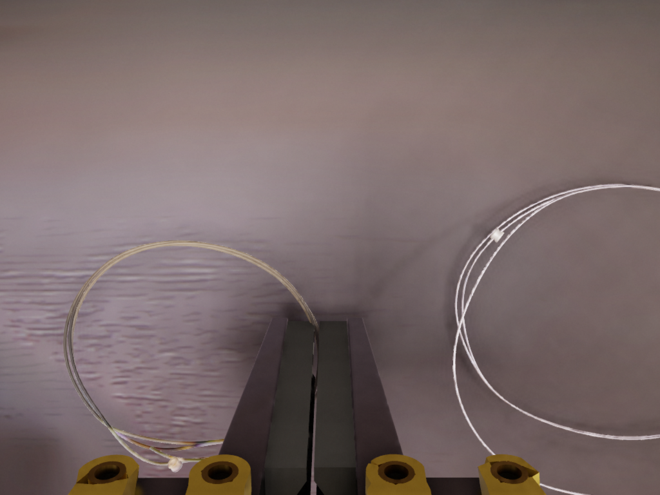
Query: Given the point at x=176, y=487 and the point at x=307, y=394, return the one farther from the camera.
A: the point at x=307, y=394
B: the point at x=176, y=487
Result: A
Query: Give me the range from the camera to the point at x=526, y=485.
A: 7.1 in
B: 4.1 in
C: 21.3 in
D: 12.3 in
Result: B
Query: What is the distance between the point at x=238, y=450 and the point at x=266, y=493, measured point to point?
Result: 0.4 in
Query: How far off is the point at x=542, y=492 from whoever took this picture?
A: 6.8 in
B: 4.0 in
Result: B
